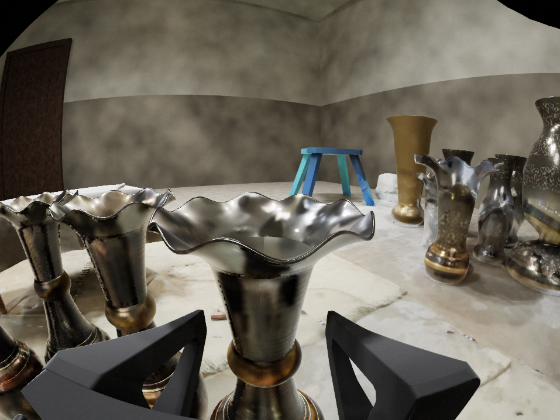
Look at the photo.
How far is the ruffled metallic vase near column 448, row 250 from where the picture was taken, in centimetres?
around 60.4 cm
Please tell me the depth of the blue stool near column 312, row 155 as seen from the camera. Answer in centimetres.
around 182.4 cm
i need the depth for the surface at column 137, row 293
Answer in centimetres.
around 15.2 cm
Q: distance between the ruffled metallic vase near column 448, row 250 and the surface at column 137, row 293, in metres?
around 0.740 m
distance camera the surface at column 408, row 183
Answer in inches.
around 47.7 in
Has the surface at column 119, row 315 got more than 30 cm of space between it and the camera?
no
